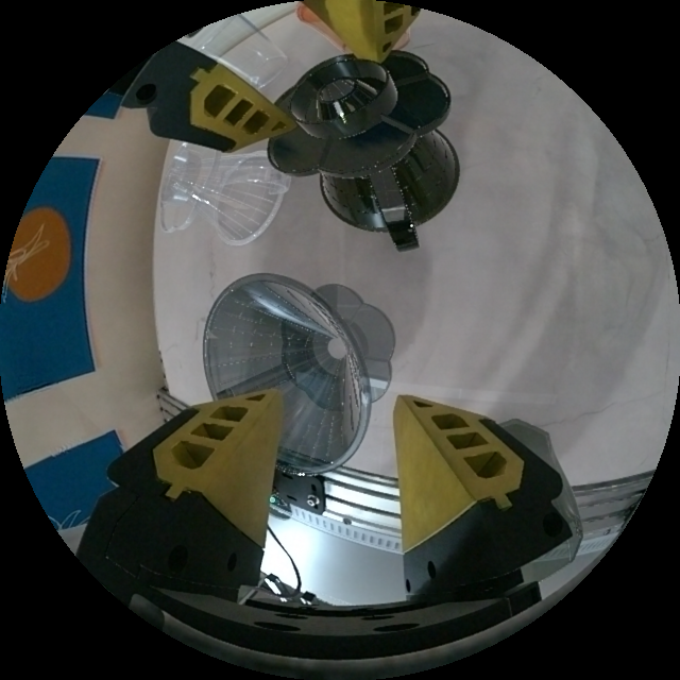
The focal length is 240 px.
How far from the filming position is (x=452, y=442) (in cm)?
5.8

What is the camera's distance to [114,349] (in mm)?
303

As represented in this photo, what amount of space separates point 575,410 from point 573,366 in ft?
0.12

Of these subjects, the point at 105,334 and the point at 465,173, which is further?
the point at 105,334

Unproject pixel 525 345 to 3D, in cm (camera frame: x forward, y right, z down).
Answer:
(12.4, 12.5, 0.4)

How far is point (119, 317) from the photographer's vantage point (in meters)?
0.31

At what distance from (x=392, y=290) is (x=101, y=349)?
1.634 feet

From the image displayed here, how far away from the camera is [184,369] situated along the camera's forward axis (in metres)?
0.31

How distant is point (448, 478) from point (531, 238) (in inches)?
6.12

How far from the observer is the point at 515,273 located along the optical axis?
0.391 ft

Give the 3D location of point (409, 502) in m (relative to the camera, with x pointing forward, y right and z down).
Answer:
(0.064, 0.024, 0.055)

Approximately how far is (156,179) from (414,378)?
0.61m

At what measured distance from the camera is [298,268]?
7.37 inches

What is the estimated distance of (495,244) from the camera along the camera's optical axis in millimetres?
121

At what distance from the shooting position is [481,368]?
14.1cm

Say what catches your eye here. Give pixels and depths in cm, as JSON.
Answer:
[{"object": "dark green coffee dripper", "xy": [374, 138], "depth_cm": 7.2}, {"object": "grey clear dripper", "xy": [333, 394], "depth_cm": 15.0}]

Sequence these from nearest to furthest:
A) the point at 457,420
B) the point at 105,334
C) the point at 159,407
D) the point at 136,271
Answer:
the point at 457,420, the point at 105,334, the point at 136,271, the point at 159,407

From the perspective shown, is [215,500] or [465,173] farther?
[465,173]
